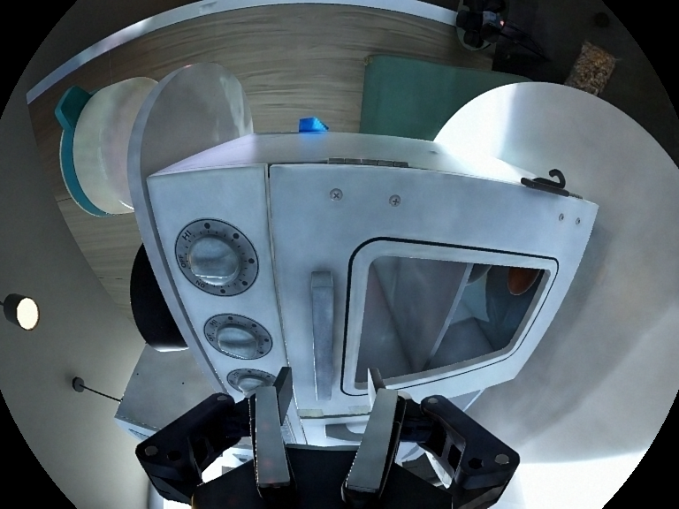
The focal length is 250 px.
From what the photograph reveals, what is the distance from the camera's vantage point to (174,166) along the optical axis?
0.439ft

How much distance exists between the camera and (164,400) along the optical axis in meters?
0.409

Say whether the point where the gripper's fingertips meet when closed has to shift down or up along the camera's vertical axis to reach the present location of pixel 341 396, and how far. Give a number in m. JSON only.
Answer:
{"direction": "down", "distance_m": 0.057}

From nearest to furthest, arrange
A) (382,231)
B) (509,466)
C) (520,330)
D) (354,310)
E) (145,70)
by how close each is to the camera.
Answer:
(509,466)
(382,231)
(354,310)
(520,330)
(145,70)

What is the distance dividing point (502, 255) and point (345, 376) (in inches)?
6.43

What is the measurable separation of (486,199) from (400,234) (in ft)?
0.205

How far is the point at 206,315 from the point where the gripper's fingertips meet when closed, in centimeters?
10.3

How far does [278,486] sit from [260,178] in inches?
5.21

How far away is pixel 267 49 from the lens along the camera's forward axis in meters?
0.984

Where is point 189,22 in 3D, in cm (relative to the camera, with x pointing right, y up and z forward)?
(-81.8, 126.6, 77.3)

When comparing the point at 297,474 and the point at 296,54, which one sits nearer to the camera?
the point at 297,474

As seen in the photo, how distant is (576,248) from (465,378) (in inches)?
7.26

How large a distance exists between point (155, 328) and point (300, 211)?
0.228 meters

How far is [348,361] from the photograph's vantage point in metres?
0.194

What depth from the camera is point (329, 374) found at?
157 mm

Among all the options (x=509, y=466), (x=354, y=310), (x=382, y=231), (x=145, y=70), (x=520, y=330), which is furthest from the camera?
(x=145, y=70)

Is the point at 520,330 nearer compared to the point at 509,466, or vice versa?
the point at 509,466

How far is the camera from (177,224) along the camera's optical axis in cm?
13.1

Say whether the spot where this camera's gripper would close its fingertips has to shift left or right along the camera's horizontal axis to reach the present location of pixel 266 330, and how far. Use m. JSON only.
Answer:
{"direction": "left", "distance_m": 0.050}

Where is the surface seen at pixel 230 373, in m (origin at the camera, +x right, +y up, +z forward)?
(-0.107, -0.117, 0.212)

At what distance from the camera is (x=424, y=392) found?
23.7cm

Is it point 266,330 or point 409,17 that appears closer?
point 266,330

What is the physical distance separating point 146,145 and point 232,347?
0.154 m

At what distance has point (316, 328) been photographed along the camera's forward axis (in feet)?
0.464

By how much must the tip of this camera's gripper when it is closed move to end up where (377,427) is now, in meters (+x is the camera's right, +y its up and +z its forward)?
(0.020, 0.019, -0.076)

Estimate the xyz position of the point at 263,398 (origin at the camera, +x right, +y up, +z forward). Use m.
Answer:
(-0.033, -0.063, 0.094)

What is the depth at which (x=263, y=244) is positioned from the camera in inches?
5.69
